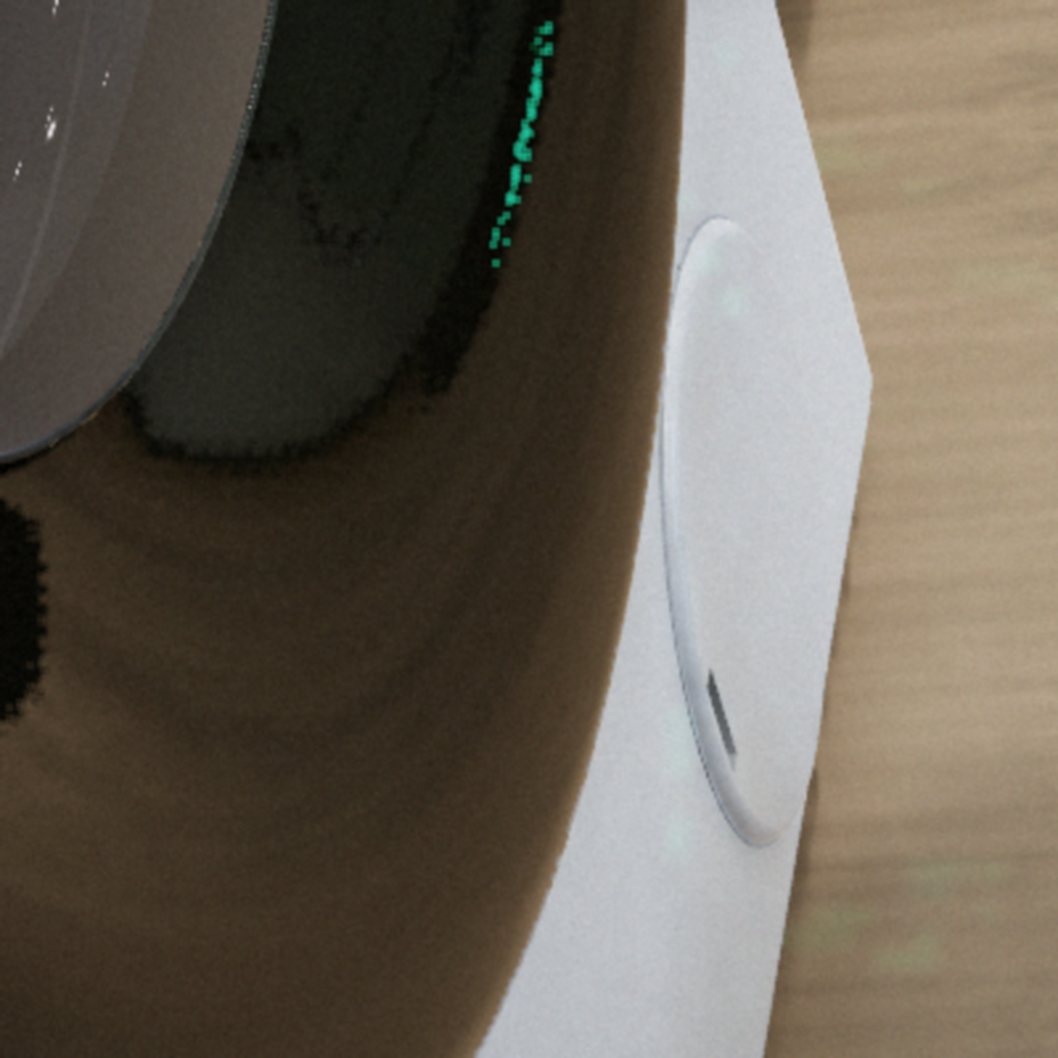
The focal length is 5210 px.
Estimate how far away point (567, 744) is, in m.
0.65
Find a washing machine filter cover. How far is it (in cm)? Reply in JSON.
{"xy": [755, 432], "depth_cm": 91.9}
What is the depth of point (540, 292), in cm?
67.2
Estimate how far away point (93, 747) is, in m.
0.52
